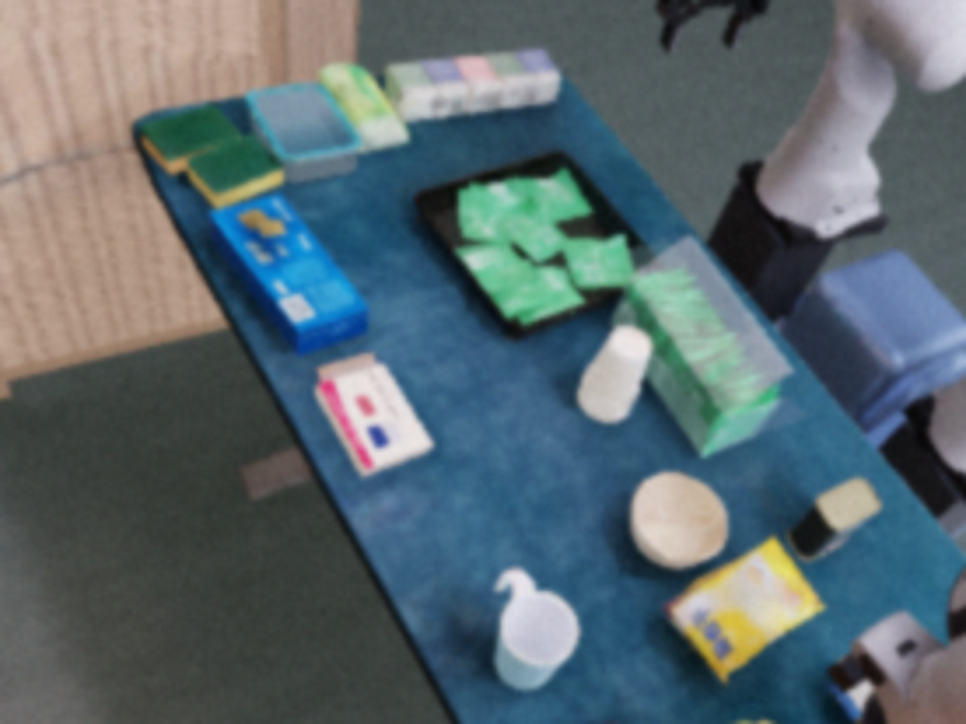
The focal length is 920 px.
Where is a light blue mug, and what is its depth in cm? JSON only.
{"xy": [526, 645], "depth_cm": 100.2}
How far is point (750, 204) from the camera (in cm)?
151.3
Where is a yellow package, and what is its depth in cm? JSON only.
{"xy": [726, 603], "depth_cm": 103.0}
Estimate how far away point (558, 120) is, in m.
1.492
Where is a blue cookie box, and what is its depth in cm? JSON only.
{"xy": [292, 271], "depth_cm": 112.8}
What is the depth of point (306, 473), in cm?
184.7
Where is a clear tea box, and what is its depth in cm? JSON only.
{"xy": [677, 288], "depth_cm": 118.2}
